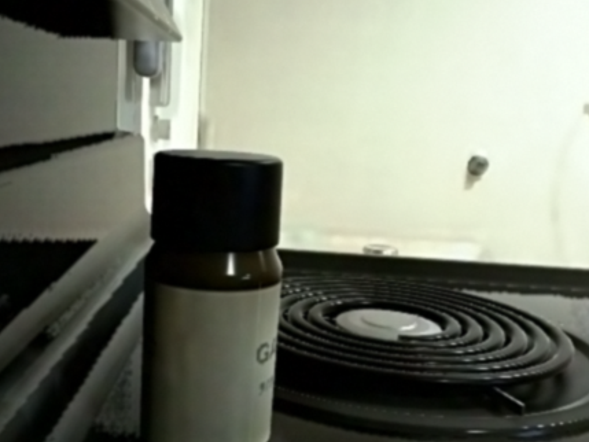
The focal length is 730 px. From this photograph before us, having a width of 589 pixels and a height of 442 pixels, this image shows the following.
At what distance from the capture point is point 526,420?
0.986 feet

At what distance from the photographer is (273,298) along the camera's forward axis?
0.225m

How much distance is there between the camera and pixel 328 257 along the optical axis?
22.57 inches

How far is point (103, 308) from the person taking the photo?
33.9 cm

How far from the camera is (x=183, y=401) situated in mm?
217

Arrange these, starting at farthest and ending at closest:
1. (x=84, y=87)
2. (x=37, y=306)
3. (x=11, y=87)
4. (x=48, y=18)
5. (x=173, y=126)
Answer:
(x=173, y=126), (x=84, y=87), (x=48, y=18), (x=11, y=87), (x=37, y=306)

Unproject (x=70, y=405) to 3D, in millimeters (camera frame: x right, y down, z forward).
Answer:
(-84, 70, 266)

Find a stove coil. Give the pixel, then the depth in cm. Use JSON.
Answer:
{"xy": [396, 341], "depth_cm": 36.2}

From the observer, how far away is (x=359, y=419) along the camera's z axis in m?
0.289

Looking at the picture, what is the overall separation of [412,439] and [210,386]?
0.334 feet

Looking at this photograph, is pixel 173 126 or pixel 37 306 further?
pixel 173 126

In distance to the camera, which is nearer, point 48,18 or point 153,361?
point 153,361

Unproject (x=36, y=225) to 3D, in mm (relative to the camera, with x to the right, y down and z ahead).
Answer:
(-105, 2, 290)

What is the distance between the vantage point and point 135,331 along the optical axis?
376 millimetres

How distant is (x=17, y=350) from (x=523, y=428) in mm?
197

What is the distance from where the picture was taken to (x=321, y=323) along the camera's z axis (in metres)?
0.383

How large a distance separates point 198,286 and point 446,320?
0.229 meters
